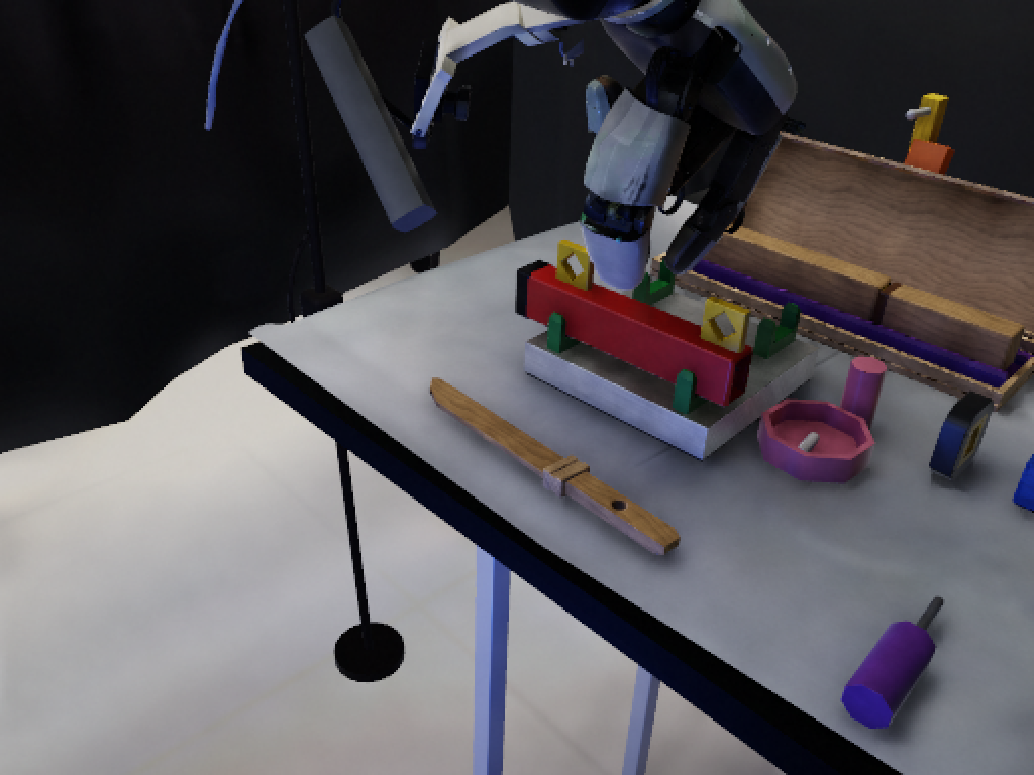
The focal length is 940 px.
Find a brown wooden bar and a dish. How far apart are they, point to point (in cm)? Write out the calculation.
Brown wooden bar: at (780, 261), depth: about 64.9 cm
Dish: at (839, 445), depth: about 51.6 cm
Offset in the image plane: about 11.9 cm
Depth offset = 64.9 - 51.6 = 13.3 cm
Total distance = sqrt(offset in the image plane^2 + depth offset^2) = sqrt(11.9^2 + 13.3^2) = 17.8 cm
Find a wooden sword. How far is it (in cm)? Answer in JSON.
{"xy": [629, 515], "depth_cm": 44.7}
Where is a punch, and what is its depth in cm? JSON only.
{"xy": [887, 660], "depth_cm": 36.5}
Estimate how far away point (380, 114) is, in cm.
35.3
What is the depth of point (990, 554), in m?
0.45
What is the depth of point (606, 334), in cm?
52.8
